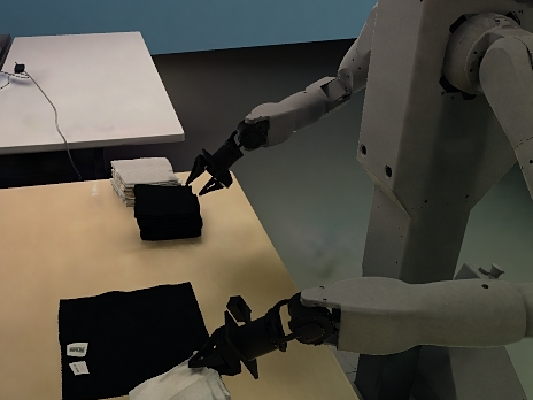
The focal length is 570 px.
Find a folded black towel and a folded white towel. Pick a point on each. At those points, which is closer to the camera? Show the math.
Folded black towel: at (152, 205), depth ≈ 154.1 cm
Folded white towel: at (203, 393), depth ≈ 90.6 cm
Comparison: 90.6 < 154.1
Closer: folded white towel
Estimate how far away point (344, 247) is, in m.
2.823
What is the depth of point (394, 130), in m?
1.208
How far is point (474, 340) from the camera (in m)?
0.855
